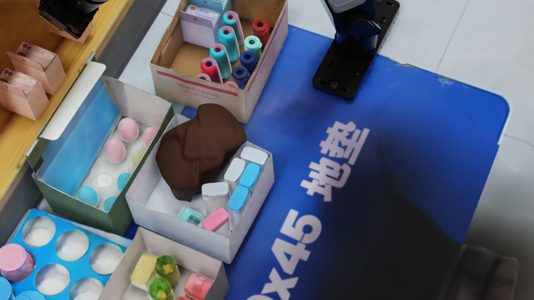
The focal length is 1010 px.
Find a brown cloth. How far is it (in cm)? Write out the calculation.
Position in the image: (189, 148)
Endpoints: (164, 179), (237, 119)
Size in pixels = sqrt((237 - 164)**2 + (179 - 119)**2) = 94 px
True size ~ 13.1 cm
Depth = focal length * true size / size in pixels = 1010 * 13.1 / 94 = 140.8 cm
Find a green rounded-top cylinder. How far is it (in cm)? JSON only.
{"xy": [165, 265], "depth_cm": 134.6}
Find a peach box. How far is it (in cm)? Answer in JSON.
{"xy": [28, 100], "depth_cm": 134.6}
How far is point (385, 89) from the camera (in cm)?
154.0
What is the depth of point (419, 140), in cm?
149.3
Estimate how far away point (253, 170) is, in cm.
138.6
